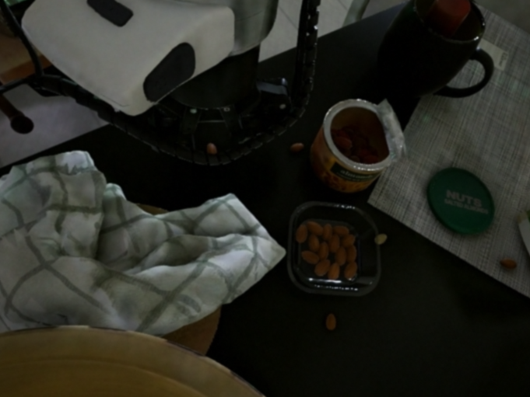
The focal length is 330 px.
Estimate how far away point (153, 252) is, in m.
0.260
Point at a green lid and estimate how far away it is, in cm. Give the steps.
Location: (452, 187)
Edge pixels: (440, 170), (481, 232)
Size in the image = √((481 - 440)² + (232 - 170)²) = 74 px
Physical size ≈ 8.4 cm
Distance from the camera = focal length · physical size / size in the image = 330 · 8.4 / 74 = 37.5 cm
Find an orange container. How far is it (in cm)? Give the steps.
Location: (338, 116)
Edge pixels: (311, 166), (399, 122)
Size in the image = √((399 - 311)² + (166 - 122)²) = 98 px
Physical size ≈ 10.6 cm
Distance from the camera = focal length · physical size / size in the image = 330 · 10.6 / 98 = 35.7 cm
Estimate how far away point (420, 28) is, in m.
0.364
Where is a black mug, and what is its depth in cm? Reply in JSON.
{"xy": [405, 56], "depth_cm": 38.9}
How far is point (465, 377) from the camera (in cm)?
33.2
